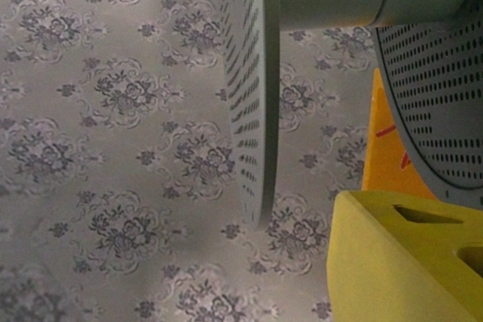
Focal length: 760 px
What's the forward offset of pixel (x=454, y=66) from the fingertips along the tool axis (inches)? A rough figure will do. I'd say 5 in.
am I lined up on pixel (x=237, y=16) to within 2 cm no
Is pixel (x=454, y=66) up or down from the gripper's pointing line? You'd move down.
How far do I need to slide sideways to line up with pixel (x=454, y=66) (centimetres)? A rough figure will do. 9 cm right.
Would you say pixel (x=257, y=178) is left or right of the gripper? Right for pixel (x=257, y=178).
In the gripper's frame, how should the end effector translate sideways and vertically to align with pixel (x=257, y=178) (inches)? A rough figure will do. The gripper should go 1 in right and 2 in down.
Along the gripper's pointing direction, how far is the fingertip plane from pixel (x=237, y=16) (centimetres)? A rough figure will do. About 14 cm.
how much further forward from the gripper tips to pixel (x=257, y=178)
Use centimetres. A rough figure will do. Roughly 8 cm.
